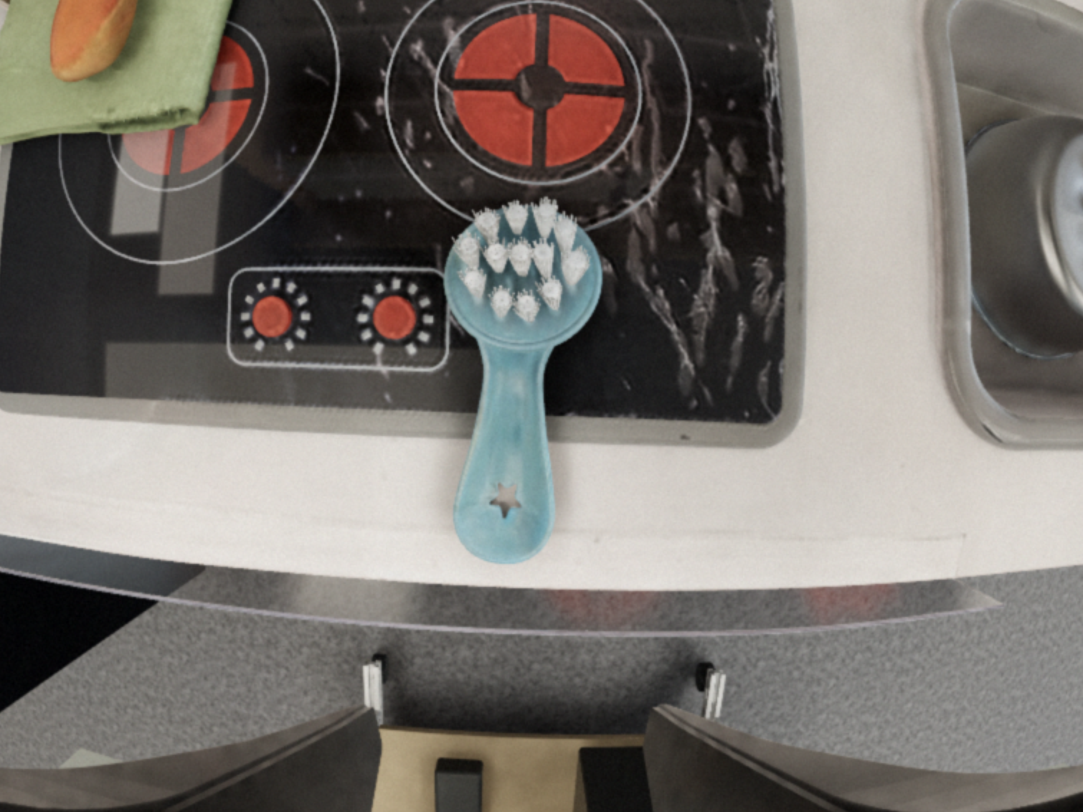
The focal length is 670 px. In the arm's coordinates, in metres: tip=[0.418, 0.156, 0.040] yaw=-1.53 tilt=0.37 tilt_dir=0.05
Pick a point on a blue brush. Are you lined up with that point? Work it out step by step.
Blue brush: at (517, 258)
Going straight down, the gripper lands at: (516, 562)
Offset right in the image ≈ 0.000 m
Offset up in the image ≈ 0.084 m
Image right, in the arm's axes = (cos(yaw), sin(yaw)) = (cos(-1.53), sin(-1.53)) = (0.041, -0.999)
Image up, in the arm's axes = (-sin(yaw), cos(yaw)) = (0.999, 0.041)
Move = offset right × image right + offset up × image up = 0.000 × (0.041, -0.999) + 0.084 × (0.999, 0.041) = (0.084, 0.003) m
Goal = tip + move = (0.418, 0.156) + (0.084, 0.003) = (0.502, 0.159) m
Length of the move = √(0.084² + 0.003²) = 0.084 m
Lined up (within 0.02 m)? 0.084 ≥ 0.02, so no
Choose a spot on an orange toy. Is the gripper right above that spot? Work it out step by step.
Orange toy: at (91, 42)
Going straight down, the gripper lands at: (516, 562)
Offset right in the image ≈ -0.130 m
Offset up in the image ≈ 0.161 m
Image right, in the arm's axes = (cos(yaw), sin(yaw)) = (cos(-1.53), sin(-1.53)) = (0.041, -0.999)
Image up, in the arm's axes = (-sin(yaw), cos(yaw)) = (0.999, 0.041)
Move = offset right × image right + offset up × image up = -0.130 × (0.041, -0.999) + 0.161 × (0.999, 0.041) = (0.156, 0.136) m
Goal = tip + move = (0.418, 0.156) + (0.156, 0.136) = (0.574, 0.292) m
Length of the move = √(0.156² + 0.136²) = 0.207 m
Lined up (within 0.02 m)? 0.207 ≥ 0.02, so no
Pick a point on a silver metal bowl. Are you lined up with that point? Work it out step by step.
Silver metal bowl: at (1050, 175)
Going straight down, the gripper lands at: (516, 562)
Offset right in the image ≈ 0.215 m
Offset up in the image ≈ 0.138 m
Image right, in the arm's axes = (cos(yaw), sin(yaw)) = (cos(-1.53), sin(-1.53)) = (0.041, -0.999)
Image up, in the arm's axes = (-sin(yaw), cos(yaw)) = (0.999, 0.041)
Move = offset right × image right + offset up × image up = 0.215 × (0.041, -0.999) + 0.138 × (0.999, 0.041) = (0.147, -0.209) m
Goal = tip + move = (0.418, 0.156) + (0.147, -0.209) = (0.565, -0.053) m
Length of the move = √(0.147² + (-0.209)²) = 0.256 m
Lined up (within 0.02 m)? 0.256 ≥ 0.02, so no
